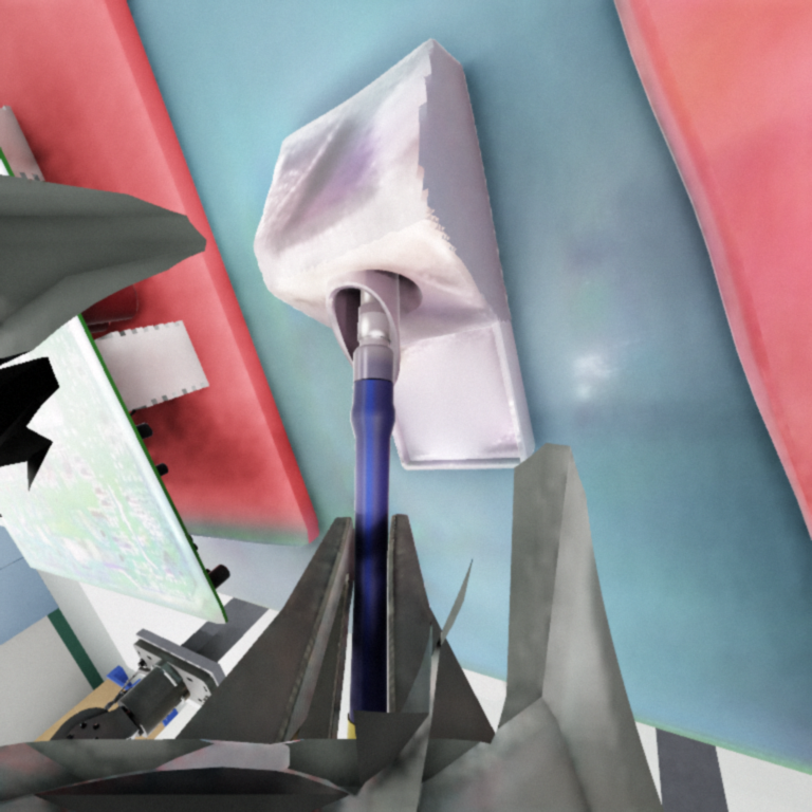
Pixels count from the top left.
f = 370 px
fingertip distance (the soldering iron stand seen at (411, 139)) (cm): 11
